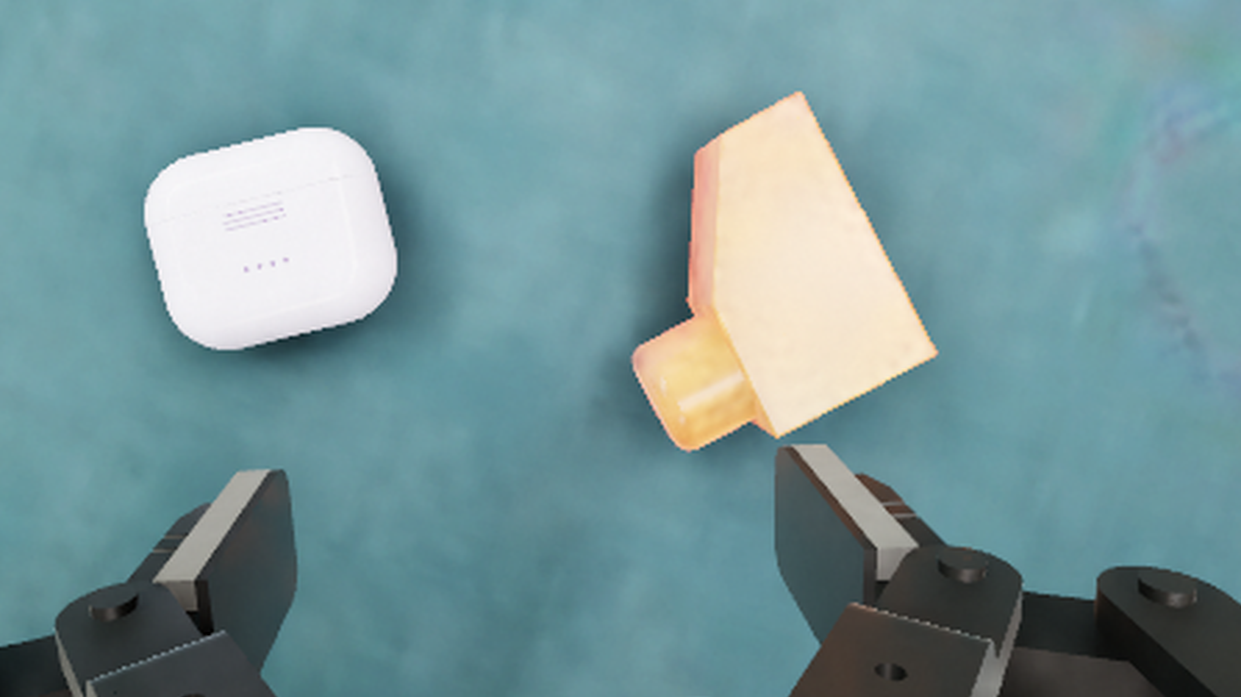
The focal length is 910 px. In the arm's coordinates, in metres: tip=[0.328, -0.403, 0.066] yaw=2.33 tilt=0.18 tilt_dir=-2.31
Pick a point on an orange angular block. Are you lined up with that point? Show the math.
Orange angular block: pixel (767, 256)
Going straight down, the gripper lands at: (534, 427)
Error right in the picture ~ 0.051 m
Error up in the picture ~ 0.039 m
Picture right, in the arm's axes = (cos(yaw), sin(yaw)) = (cos(2.33), sin(2.33)) = (-0.688, 0.725)
Picture up, in the arm's axes = (-sin(yaw), cos(yaw)) = (-0.725, -0.688)
Move = error right * picture right + error up * picture up = 0.051 * (-0.688, 0.725) + 0.039 * (-0.725, -0.688) = (-0.063, 0.010) m
Goal = tip + move = (0.328, -0.403) + (-0.063, 0.010) = (0.265, -0.393) m
Distance to move = sqrt((-0.063)**2 + 0.010**2) = 0.064 m
Lined up (within 0.02 m)? 0.064 >= 0.02, so no
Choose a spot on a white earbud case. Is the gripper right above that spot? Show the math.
White earbud case: pixel (270, 198)
Going straight down, the gripper lands at: (534, 427)
Error right in the picture ~ -0.056 m
Error up in the picture ~ 0.057 m
Picture right, in the arm's axes = (cos(yaw), sin(yaw)) = (cos(2.33), sin(2.33)) = (-0.688, 0.725)
Picture up, in the arm's axes = (-sin(yaw), cos(yaw)) = (-0.725, -0.688)
Move = error right * picture right + error up * picture up = -0.056 * (-0.688, 0.725) + 0.057 * (-0.725, -0.688) = (-0.003, -0.080) m
Goal = tip + move = (0.328, -0.403) + (-0.003, -0.080) = (0.325, -0.483) m
Distance to move = sqrt((-0.003)**2 + (-0.080)**2) = 0.080 m
Lined up (within 0.02 m)? 0.080 >= 0.02, so no
